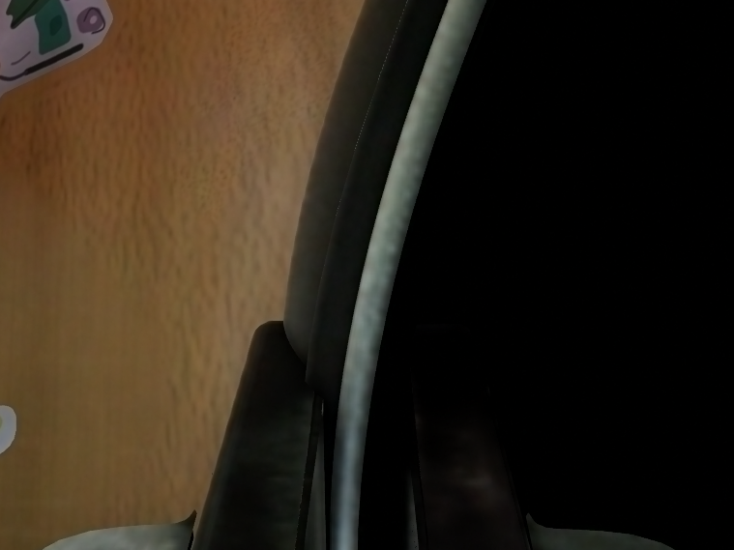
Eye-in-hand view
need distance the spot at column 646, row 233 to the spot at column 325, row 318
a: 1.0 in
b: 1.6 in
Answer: b
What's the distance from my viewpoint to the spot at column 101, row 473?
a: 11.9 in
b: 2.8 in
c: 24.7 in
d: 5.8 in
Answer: d
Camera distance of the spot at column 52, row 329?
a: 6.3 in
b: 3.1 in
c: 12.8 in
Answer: a
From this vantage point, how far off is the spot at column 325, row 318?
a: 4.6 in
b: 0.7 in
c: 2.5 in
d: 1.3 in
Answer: c
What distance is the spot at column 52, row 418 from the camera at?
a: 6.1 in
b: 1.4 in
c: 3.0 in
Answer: a
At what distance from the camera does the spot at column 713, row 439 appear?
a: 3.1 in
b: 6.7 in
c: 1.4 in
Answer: a
